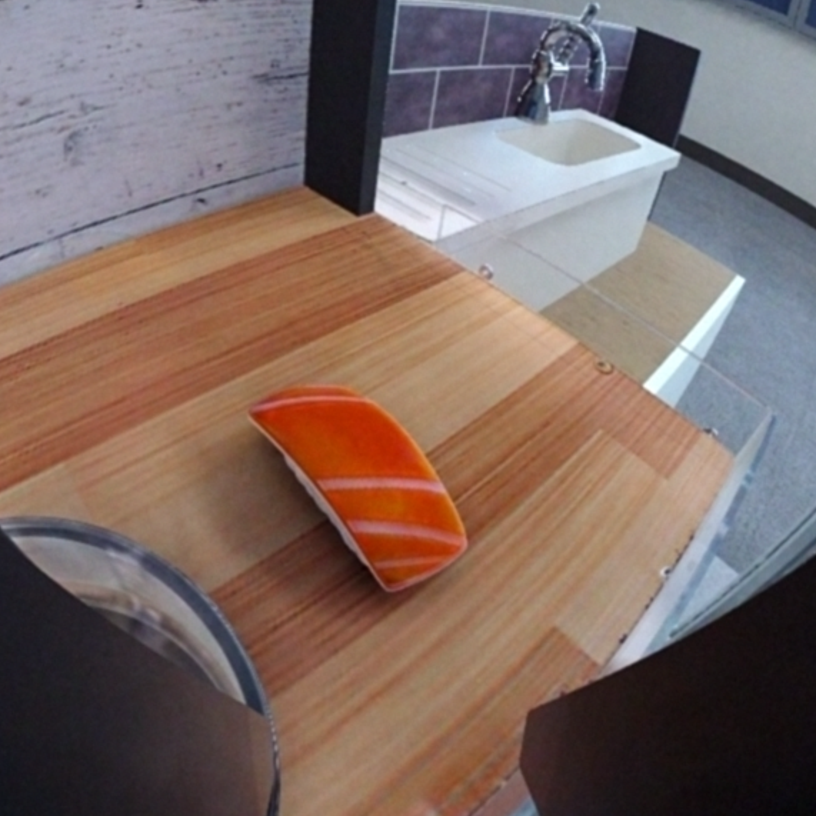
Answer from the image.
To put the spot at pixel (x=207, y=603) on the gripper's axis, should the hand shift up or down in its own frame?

It's up in the gripper's frame.

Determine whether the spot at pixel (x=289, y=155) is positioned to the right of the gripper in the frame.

No.

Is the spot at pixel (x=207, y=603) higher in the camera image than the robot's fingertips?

Yes.

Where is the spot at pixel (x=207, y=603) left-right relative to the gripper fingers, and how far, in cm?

Close to 3.4 centimetres left.

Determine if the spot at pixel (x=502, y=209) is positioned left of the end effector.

No.

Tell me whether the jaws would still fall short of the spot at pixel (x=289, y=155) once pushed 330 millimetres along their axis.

No.

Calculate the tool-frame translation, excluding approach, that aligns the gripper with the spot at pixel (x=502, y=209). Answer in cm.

It's 7.7 centimetres right and 14.1 centimetres up.

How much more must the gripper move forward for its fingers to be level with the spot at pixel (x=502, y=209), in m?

That'd be 0.228 metres.

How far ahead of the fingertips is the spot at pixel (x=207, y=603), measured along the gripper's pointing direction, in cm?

Close to 2.6 centimetres.

